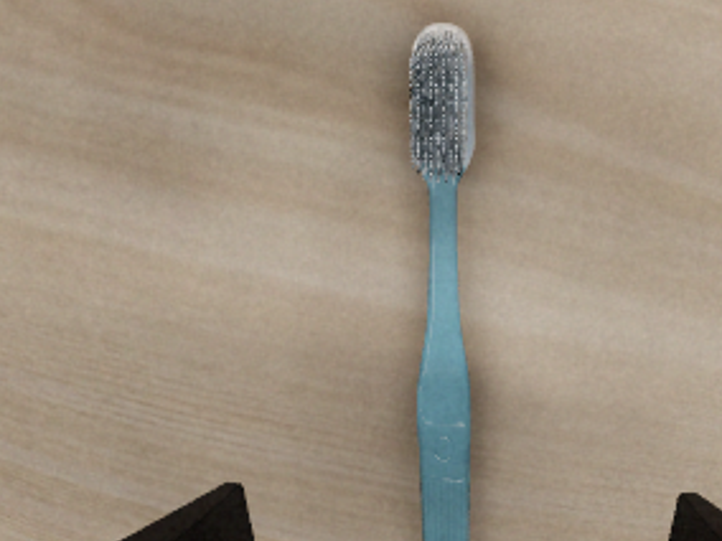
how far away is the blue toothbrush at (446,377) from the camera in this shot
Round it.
I'd estimate 16 centimetres.

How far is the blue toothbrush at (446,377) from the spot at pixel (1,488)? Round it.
My estimate is 15 centimetres.

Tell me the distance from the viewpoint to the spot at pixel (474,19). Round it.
Depth: 13 centimetres.

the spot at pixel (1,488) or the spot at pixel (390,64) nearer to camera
The spot at pixel (390,64) is closer to the camera.

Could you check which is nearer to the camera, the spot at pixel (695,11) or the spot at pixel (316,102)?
The spot at pixel (695,11) is the nearer one.

